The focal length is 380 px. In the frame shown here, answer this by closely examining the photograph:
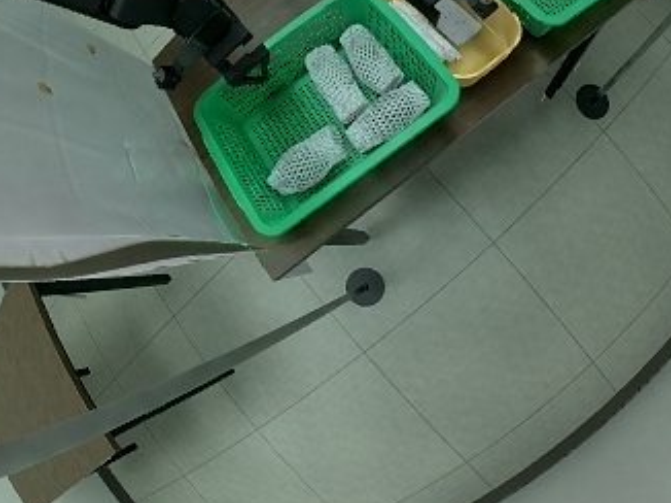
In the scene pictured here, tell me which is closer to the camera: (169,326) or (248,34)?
(248,34)

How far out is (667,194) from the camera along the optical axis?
1.035m

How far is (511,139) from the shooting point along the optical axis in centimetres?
120.3

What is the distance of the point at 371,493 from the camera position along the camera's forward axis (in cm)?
137.1

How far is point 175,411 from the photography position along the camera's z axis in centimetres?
161.2

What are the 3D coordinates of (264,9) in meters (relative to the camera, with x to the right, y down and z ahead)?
(-0.151, -0.471, 0.643)

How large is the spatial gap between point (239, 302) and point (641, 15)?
2.076 metres

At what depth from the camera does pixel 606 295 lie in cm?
112.2

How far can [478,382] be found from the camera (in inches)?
49.43

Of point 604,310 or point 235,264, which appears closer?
point 604,310

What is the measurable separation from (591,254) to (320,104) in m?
1.095

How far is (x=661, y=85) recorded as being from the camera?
1.011 meters

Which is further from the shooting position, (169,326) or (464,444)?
(169,326)

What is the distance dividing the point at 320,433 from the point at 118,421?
128.9 centimetres

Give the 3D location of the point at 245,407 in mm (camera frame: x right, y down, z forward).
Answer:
(-380, 658, 1505)

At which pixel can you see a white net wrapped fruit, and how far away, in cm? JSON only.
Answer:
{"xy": [291, 163], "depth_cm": 55.8}

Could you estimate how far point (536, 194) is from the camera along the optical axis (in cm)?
118.7

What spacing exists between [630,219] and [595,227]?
153 mm

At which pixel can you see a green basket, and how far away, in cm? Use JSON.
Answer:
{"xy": [536, 23], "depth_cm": 45.8}
